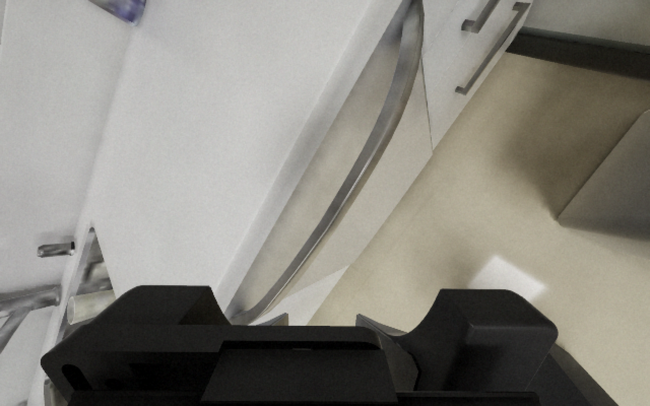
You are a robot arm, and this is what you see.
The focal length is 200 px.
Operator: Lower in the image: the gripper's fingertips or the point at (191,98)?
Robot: The gripper's fingertips
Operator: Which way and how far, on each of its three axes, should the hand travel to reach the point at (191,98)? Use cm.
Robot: Left 20.9 centimetres, up 17.3 centimetres and forward 25.2 centimetres
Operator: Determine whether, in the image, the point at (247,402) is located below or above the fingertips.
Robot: Below
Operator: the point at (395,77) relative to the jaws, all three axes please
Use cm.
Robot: Right 8.9 centimetres, up 18.7 centimetres and forward 17.4 centimetres
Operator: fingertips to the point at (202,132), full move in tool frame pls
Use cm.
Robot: Left 17.8 centimetres, up 12.3 centimetres and forward 20.9 centimetres
